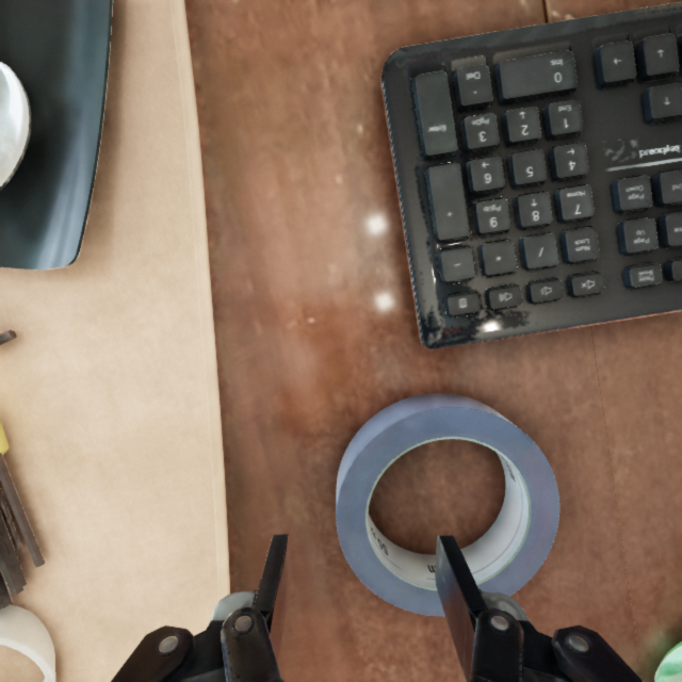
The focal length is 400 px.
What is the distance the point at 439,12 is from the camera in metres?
0.19

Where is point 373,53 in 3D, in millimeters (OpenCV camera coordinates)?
(16, -139, 196)

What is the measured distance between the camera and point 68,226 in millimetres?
171

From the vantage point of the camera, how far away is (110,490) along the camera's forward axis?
0.22 m

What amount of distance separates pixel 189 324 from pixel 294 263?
0.203 feet

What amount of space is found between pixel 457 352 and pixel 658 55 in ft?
0.52

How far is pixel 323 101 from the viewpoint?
19.9 centimetres

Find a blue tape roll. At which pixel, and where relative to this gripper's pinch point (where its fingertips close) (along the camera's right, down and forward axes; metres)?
(404, 584), offset (0.023, 0.039, 0.041)

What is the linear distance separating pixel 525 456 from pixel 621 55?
0.19 m

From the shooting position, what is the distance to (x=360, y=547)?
7.83 inches

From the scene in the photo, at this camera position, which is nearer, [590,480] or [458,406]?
[458,406]

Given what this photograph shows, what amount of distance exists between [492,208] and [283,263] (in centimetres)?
10.3

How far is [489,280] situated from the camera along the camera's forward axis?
7.35 inches

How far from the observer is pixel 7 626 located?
211 millimetres

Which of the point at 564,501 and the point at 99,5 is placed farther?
the point at 564,501

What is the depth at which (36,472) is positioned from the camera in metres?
0.21

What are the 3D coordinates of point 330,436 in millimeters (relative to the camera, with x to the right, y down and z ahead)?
(-6, 52, 220)
